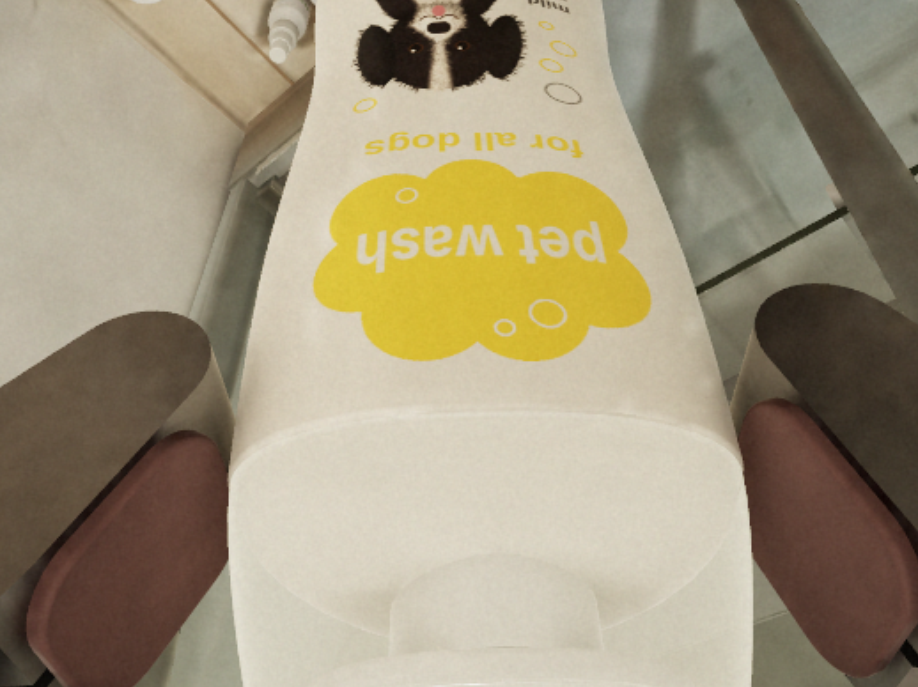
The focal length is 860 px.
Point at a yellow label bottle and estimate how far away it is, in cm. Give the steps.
Position in the image: (474, 255)
Opposite edges: (246, 351), (714, 351)
Span in pixels = 714 − 246 = 468 px
Physical span ≈ 6.8 cm
Depth = focal length × physical span ÷ span in pixels = 860 × 6.8 ÷ 468 = 12.5 cm
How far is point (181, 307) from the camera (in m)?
0.679
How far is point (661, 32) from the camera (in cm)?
67.6
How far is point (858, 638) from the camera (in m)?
0.104
